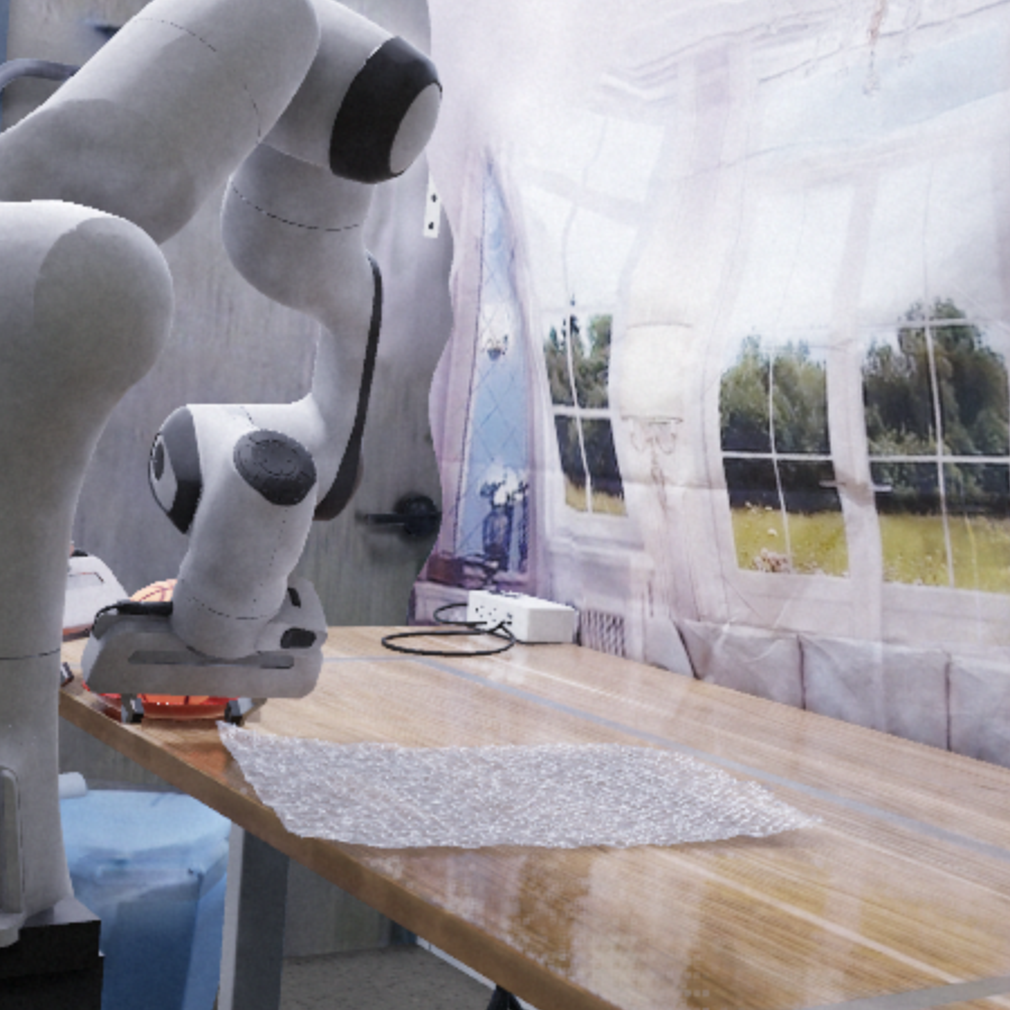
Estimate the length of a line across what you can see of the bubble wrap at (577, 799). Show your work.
Actual size ~ 42.4 cm
Endpoints: (246, 781), (805, 813)
Size in the image = sqrt((805 - 246)**2 + (813 - 781)**2) = 560 px
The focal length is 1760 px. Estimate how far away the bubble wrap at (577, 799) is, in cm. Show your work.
Depth = focal length * actual size / size in the image = 1760 * 42.4 / 560 = 133.3 cm
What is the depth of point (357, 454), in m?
1.48
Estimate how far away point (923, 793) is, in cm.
148.6
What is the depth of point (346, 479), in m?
1.48
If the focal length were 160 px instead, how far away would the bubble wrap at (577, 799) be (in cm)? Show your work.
Depth = focal length * actual size / size in the image = 160 * 42.4 / 560 = 12.1 cm
